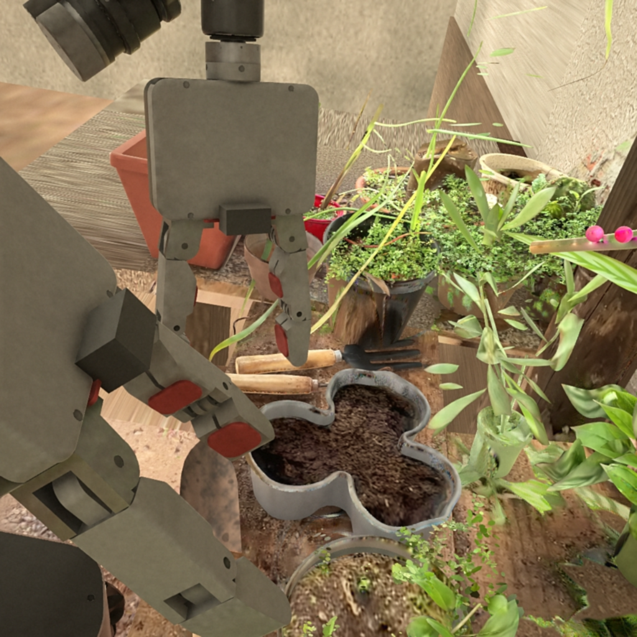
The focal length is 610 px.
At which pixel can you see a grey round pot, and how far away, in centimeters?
[388,569], 44.3 centimeters

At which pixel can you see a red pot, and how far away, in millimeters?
[327,204], 936 millimeters

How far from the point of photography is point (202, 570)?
27.8 cm

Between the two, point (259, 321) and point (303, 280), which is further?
point (259, 321)

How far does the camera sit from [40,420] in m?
0.232

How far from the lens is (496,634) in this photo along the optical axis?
1.136ft

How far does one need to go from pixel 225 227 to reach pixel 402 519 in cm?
30.4

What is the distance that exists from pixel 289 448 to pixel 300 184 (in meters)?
0.252

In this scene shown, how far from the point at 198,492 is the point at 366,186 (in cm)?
66.4

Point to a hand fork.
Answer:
[316,358]

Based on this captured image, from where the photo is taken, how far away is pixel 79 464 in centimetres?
24.5

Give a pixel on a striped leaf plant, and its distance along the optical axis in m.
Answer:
(570, 474), 0.519 m

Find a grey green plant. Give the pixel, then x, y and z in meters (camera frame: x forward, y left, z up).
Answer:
[488, 455], at (0.672, -0.186, -0.150)

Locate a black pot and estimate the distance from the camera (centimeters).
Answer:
(375, 283), 73.8 centimeters

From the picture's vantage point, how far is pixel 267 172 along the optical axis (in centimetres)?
54.0

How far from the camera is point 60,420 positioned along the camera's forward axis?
0.791ft

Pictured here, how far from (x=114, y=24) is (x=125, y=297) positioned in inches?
18.50

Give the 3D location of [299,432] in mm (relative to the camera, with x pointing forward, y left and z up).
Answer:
(617, 19, -115)

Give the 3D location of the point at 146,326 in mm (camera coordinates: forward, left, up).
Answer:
(292, 82, -4)

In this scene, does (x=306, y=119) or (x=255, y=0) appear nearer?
(x=255, y=0)

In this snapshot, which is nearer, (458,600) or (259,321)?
(458,600)

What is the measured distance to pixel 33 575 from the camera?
1027mm

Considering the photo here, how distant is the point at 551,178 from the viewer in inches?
47.84
